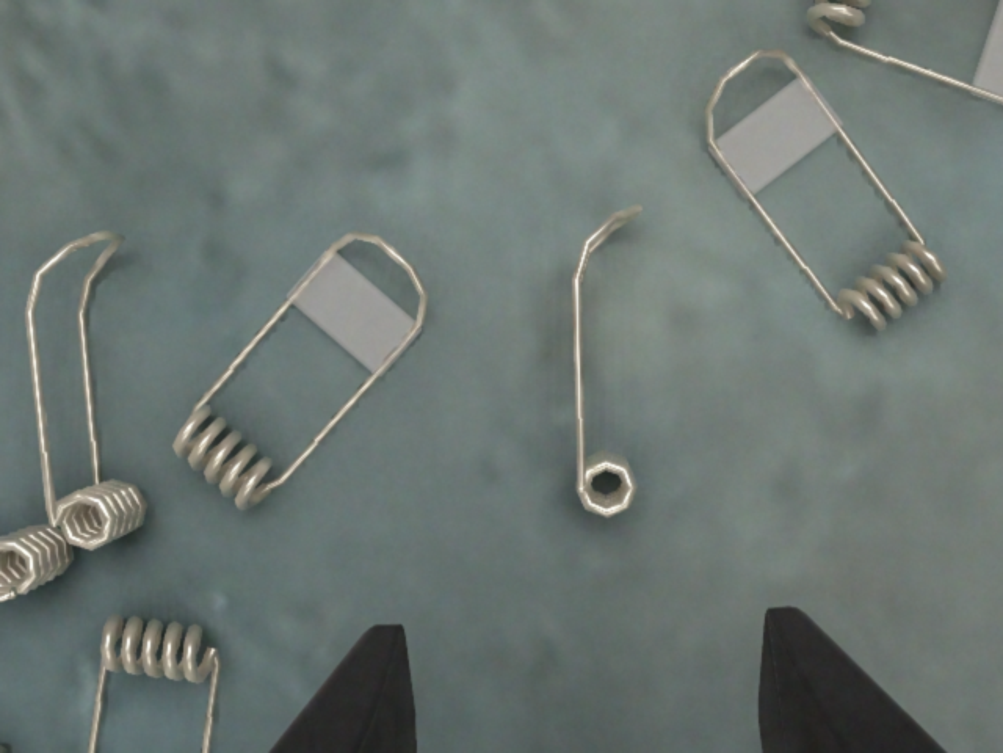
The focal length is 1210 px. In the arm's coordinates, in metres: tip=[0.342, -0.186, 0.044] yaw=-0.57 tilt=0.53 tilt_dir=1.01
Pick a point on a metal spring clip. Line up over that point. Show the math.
Metal spring clip: at (583, 482)
Going straight down, the gripper lands at: (578, 562)
Gap right in the image ~ 0.001 m
Gap up in the image ~ 0.014 m
Image right, in the arm's axes = (cos(yaw), sin(yaw)) = (cos(-0.57), sin(-0.57)) = (0.842, -0.540)
Image up, in the arm's axes = (-sin(yaw), cos(yaw)) = (0.540, 0.842)
Move = gap right * image right + gap up * image up = 0.001 * (0.842, -0.540) + 0.014 * (0.540, 0.842) = (0.008, 0.011) m
New position = tip + move = (0.342, -0.186) + (0.008, 0.011) = (0.350, -0.175) m
Distance to move = sqrt(0.008**2 + 0.011**2) = 0.014 m
Lined up before moving (within 0.02 m)? 0.014 < 0.02, so yes
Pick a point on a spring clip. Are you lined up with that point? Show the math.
Spring clip: at (174, 673)
Going straight down, the gripper lands at: (578, 562)
Gap right in the image ~ -0.053 m
Gap up in the image ~ -0.010 m
Image right, in the arm's axes = (cos(yaw), sin(yaw)) = (cos(-0.57), sin(-0.57)) = (0.842, -0.540)
Image up, in the arm's axes = (-sin(yaw), cos(yaw)) = (0.540, 0.842)
Move = gap right * image right + gap up * image up = -0.053 * (0.842, -0.540) + (-0.010) * (0.540, 0.842) = (-0.050, 0.020) m
New position = tip + move = (0.342, -0.186) + (-0.050, 0.020) = (0.292, -0.166) m
Distance to move = sqrt((-0.050)**2 + 0.020**2) = 0.054 m
Lined up (within 0.02 m)? 0.054 >= 0.02, so no
